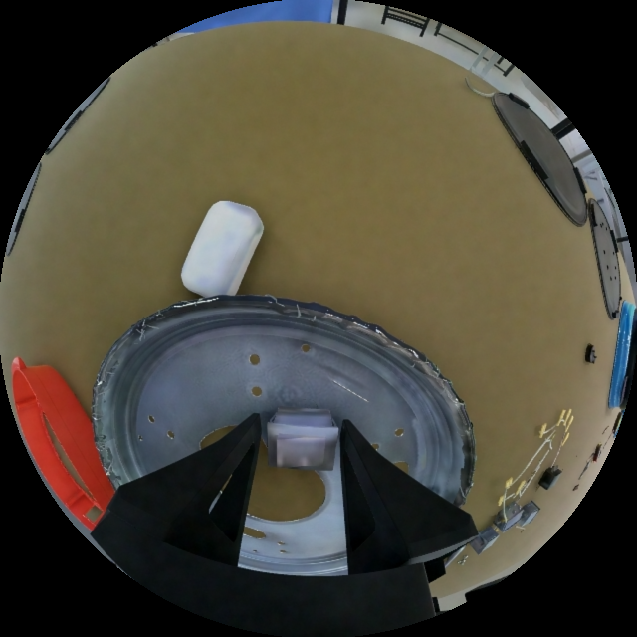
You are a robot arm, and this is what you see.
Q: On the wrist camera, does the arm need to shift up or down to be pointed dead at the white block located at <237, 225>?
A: up
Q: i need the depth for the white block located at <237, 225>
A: 8.3 cm
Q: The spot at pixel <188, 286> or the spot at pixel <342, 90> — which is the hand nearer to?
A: the spot at pixel <188, 286>
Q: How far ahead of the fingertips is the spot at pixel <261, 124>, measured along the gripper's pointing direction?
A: 5.9 cm
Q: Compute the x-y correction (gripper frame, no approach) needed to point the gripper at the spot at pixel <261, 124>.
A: left by 2.9 cm, up by 17.1 cm
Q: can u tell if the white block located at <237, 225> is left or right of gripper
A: left
